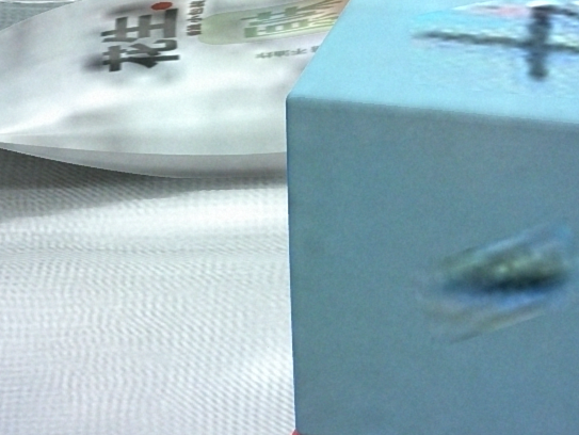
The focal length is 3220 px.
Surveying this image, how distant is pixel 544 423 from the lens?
573 millimetres

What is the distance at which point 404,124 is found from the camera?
0.555 meters

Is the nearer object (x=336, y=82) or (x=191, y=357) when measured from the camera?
(x=336, y=82)

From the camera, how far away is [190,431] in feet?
2.666

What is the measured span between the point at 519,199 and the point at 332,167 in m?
0.033

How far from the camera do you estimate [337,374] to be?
58.0 centimetres

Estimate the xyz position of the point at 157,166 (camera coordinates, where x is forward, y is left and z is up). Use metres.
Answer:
(0.930, 0.038, 0.015)

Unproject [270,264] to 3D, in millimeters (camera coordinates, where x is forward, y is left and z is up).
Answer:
(888, 5, -13)

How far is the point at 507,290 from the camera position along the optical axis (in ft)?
1.849

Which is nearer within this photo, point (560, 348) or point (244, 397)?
point (560, 348)

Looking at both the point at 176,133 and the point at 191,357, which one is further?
the point at 176,133

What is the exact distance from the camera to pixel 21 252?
90.5 centimetres

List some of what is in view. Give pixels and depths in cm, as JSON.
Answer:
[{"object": "white snack bag", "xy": [36, 98], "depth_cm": 92.9}, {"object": "blue cube block", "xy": [544, 294], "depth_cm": 56.2}]

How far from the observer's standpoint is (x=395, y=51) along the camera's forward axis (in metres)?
0.574

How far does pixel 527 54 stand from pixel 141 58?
0.381 meters

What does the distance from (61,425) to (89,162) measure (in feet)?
0.421

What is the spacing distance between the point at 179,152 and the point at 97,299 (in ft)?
0.240

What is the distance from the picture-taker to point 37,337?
0.856m
